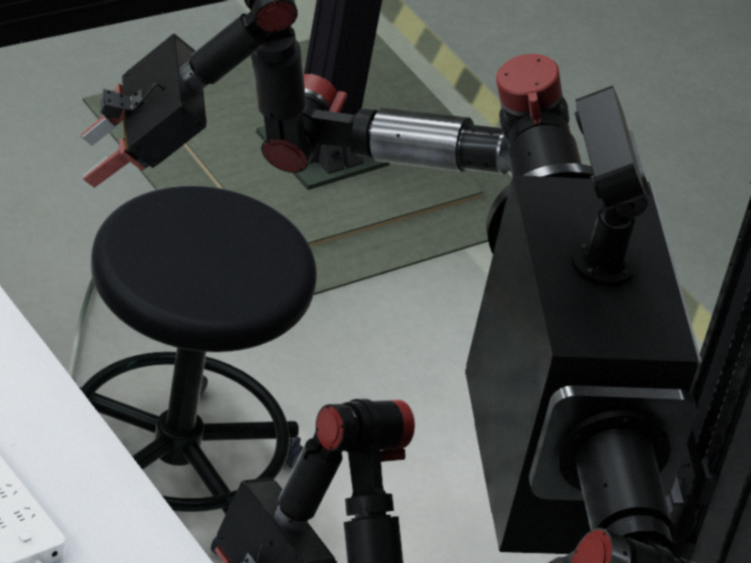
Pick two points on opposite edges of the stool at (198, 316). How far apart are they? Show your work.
Actual span: about 47.7 cm
Opposite edges: (183, 511), (209, 186)
Span in the image = sqrt((209 - 183)^2 + (511 - 186)^2) = 326 px
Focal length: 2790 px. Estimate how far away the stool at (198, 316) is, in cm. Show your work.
Depth = focal length * actual span / span in the image = 2790 * 47.7 / 326 = 408.2 cm
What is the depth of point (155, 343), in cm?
447.8
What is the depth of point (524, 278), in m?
3.007
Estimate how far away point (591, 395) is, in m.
2.865
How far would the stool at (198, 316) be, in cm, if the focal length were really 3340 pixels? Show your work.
Depth = focal length * actual span / span in the image = 3340 * 47.7 / 326 = 488.7 cm
